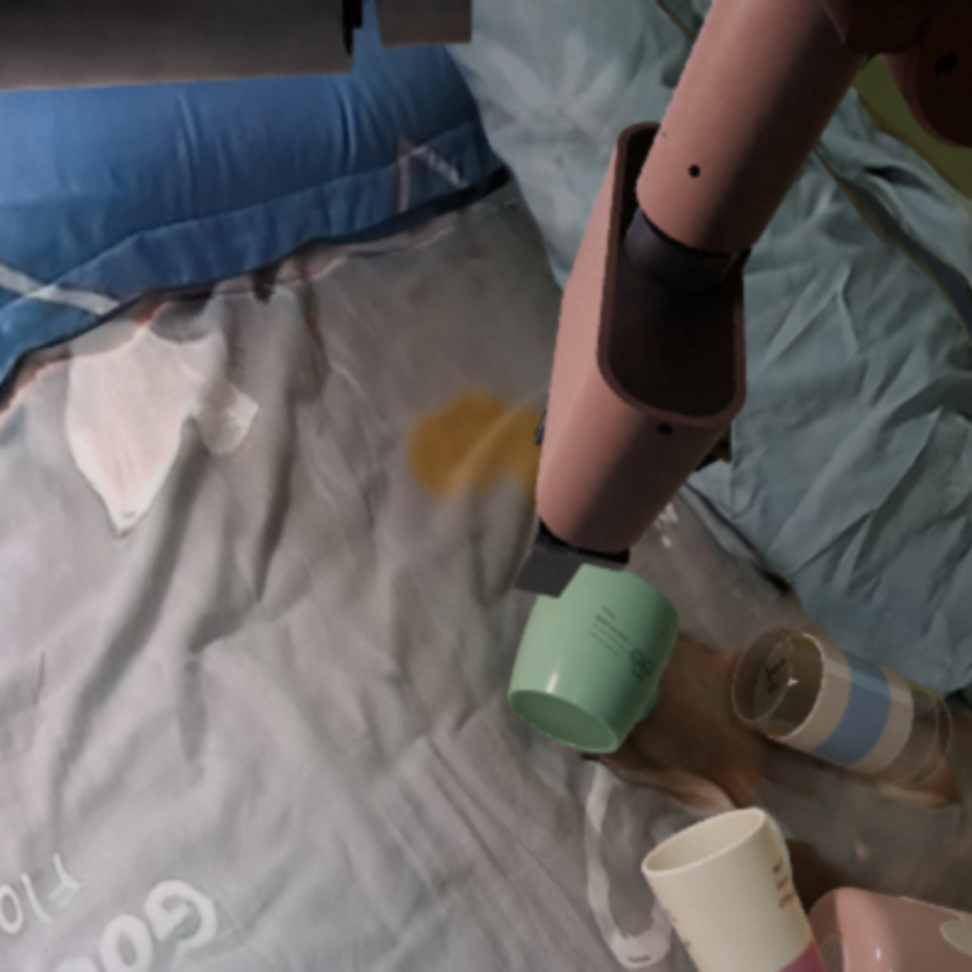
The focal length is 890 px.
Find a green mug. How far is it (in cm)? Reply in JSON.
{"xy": [591, 684], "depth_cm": 51.3}
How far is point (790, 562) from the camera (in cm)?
70.3
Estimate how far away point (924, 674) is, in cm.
69.3
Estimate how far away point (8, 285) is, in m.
0.49
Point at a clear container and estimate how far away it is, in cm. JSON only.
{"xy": [805, 679], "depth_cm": 58.8}
